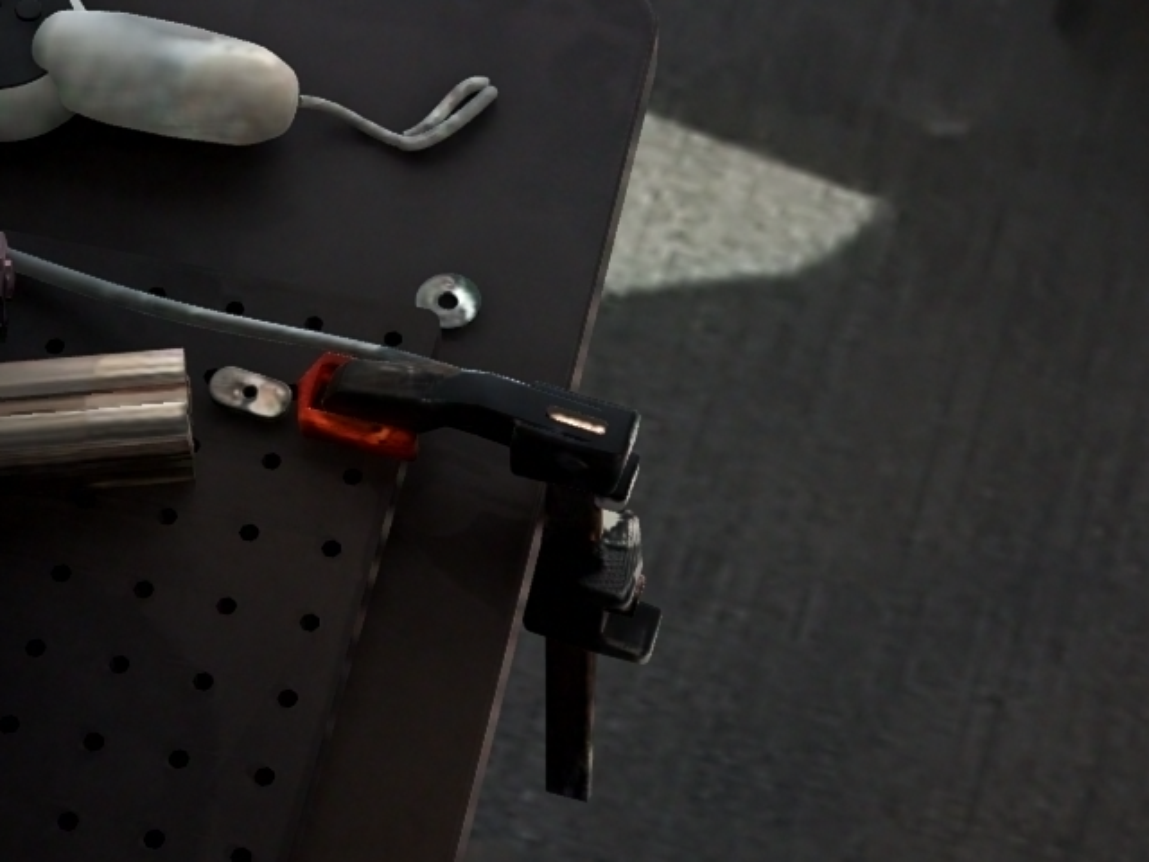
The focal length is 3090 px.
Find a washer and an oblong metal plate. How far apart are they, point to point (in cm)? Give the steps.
Washer: pixel (460, 311), depth ≈ 97.8 cm
Oblong metal plate: pixel (273, 401), depth ≈ 94.3 cm
Offset in the image plane ≈ 6.3 cm
Depth offset = 97.8 - 94.3 = 3.5 cm
Straight-line distance = √(offset in the image plane² + depth offset²) = √(6.3² + 3.5²) = 7.2 cm
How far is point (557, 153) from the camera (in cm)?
101.3
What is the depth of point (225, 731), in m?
0.890
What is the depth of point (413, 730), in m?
0.905
